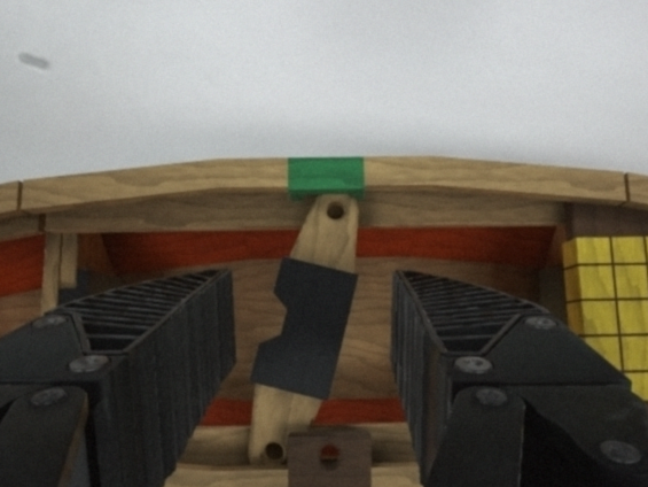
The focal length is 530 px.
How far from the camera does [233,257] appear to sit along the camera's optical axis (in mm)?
200

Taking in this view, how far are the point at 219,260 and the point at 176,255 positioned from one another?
0.051 feet

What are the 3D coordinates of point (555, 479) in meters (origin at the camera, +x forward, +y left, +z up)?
(0.061, -0.027, -0.028)

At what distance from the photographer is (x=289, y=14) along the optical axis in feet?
0.96

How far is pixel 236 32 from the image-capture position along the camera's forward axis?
0.959 ft

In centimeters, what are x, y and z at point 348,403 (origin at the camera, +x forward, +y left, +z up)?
(18.9, -0.9, -5.7)

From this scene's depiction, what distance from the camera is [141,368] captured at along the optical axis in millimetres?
85

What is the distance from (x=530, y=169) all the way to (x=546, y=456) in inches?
4.17

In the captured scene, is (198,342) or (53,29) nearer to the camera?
(198,342)

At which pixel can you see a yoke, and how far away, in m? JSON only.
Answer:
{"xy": [287, 378], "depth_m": 0.146}

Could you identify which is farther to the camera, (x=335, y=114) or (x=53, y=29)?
(x=53, y=29)

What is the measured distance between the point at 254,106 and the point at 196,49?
4.5cm

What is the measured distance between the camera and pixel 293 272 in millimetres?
151

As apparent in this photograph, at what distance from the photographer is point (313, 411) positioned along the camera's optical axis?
0.479 ft

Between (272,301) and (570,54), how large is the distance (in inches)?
8.07

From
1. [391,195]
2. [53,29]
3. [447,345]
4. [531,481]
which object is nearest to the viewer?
[531,481]

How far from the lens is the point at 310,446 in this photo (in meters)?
0.14

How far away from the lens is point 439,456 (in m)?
0.05
